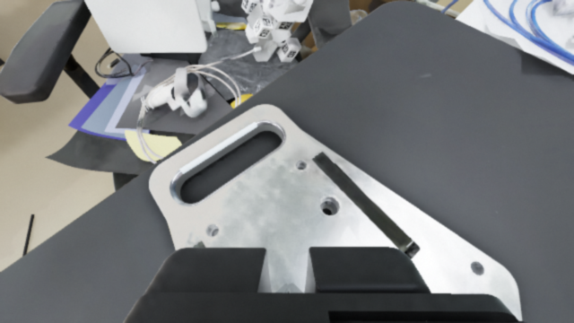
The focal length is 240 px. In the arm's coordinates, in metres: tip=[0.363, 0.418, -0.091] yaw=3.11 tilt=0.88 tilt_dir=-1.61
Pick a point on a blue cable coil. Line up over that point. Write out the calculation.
Blue cable coil: at (540, 40)
Spot straight below the gripper: (288, 289)
Gap right in the image ≈ 0.312 m
Gap up in the image ≈ 0.273 m
Image right, in the arm's axes = (cos(yaw), sin(yaw)) = (cos(3.11), sin(3.11)) = (-1.000, 0.032)
Image up, in the arm's axes = (-sin(yaw), cos(yaw)) = (-0.032, -1.000)
Move = gap right × image right + gap up × image up = 0.312 × (-1.000, 0.032) + 0.273 × (-0.032, -1.000) = (-0.321, -0.263) m
Goal = tip + move = (0.363, 0.418) + (-0.321, -0.263) = (0.042, 0.155) m
Distance to move = √((-0.321)² + (-0.263)²) = 0.415 m
Lined up already (within 0.02 m)? 0.415 ≥ 0.02, so no
